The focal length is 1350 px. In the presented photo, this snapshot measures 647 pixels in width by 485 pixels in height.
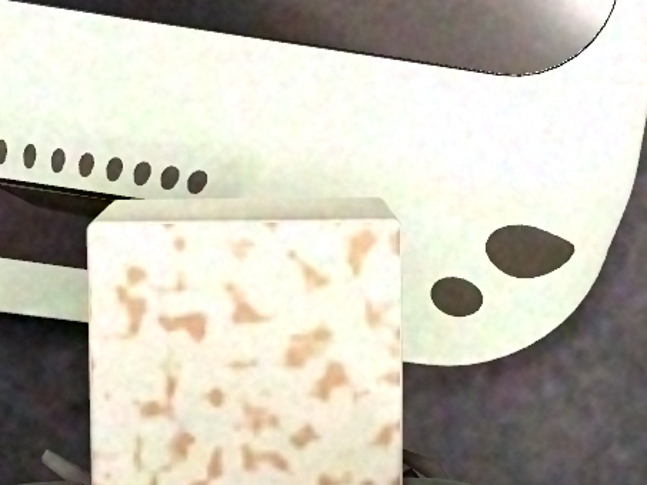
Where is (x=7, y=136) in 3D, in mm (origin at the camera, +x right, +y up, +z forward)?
(-40, 13, 169)

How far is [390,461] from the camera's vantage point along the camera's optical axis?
0.437ft

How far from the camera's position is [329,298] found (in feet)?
0.429

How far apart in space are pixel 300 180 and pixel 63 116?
3.2cm

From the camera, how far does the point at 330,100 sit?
0.568 ft

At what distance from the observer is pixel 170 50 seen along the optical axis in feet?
0.556

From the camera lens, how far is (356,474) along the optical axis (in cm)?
13.3

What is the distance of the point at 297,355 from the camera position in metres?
0.131

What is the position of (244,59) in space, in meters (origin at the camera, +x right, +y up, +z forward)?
(-0.010, 0.023, 0.171)

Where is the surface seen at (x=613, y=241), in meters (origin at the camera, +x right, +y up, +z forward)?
(0.046, 0.000, 0.216)

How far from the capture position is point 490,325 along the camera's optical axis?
19.1 centimetres

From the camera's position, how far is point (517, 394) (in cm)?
21.7

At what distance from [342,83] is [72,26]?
35 mm

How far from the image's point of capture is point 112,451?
0.434 feet
